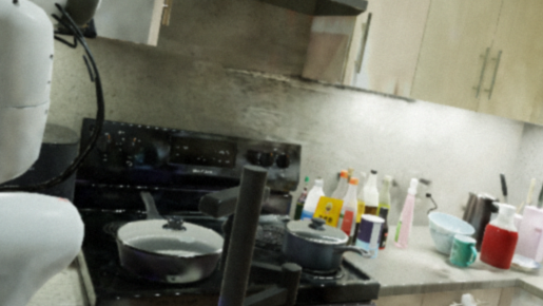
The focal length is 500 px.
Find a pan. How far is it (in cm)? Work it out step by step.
Location: (208, 264)
Edge pixels: (120, 258), (213, 269)
Size in pixels = √((213 − 120)² + (269 − 258)²) = 94 px
Real size ≈ 21.7 cm
Distance from the camera = focal length × real size / size in pixels = 500 × 21.7 / 94 = 115.4 cm
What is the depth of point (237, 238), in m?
0.70
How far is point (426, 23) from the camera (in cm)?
183.9
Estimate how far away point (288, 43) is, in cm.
190.2
